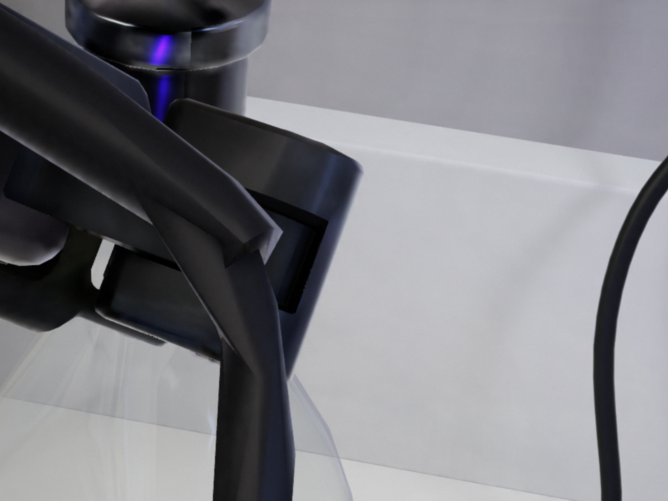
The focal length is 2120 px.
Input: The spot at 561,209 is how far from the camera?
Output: 59.1 centimeters
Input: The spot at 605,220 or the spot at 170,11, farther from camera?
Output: the spot at 605,220
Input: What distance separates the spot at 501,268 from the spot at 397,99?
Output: 5.8 centimeters
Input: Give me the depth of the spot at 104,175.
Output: 16.2 centimeters
